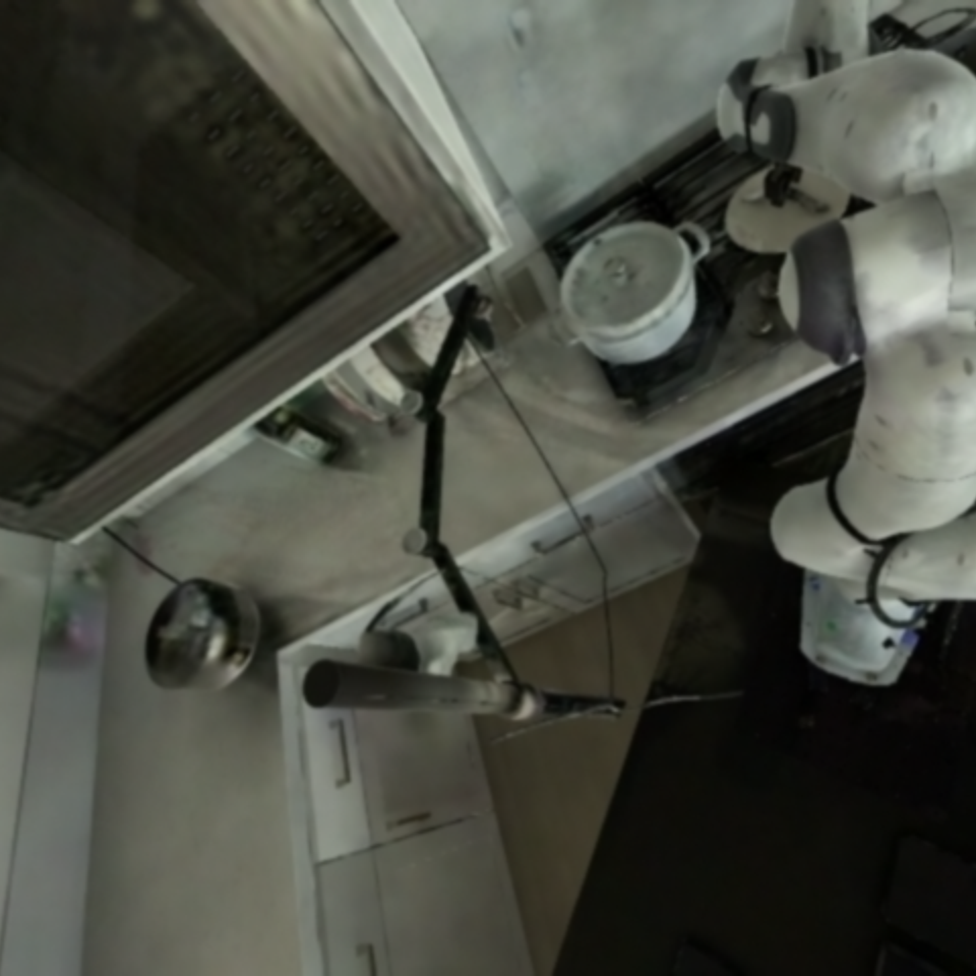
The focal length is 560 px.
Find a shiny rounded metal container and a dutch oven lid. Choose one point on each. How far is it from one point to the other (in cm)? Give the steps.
Shiny rounded metal container: at (190, 643), depth ≈ 119.6 cm
Dutch oven lid: at (619, 283), depth ≈ 97.4 cm
Gap in the image plane ≈ 111.8 cm
Depth gap = 119.6 − 97.4 = 22.2 cm
Distance = √(gap in the image plane² + depth gap²) = √(111.8² + 22.2²) = 114.0 cm
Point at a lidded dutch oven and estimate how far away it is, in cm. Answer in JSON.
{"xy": [641, 348], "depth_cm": 98.1}
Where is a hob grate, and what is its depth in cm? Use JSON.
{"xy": [651, 175], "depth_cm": 118.5}
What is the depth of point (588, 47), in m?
1.01
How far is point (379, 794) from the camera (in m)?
1.37
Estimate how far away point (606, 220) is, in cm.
125.4
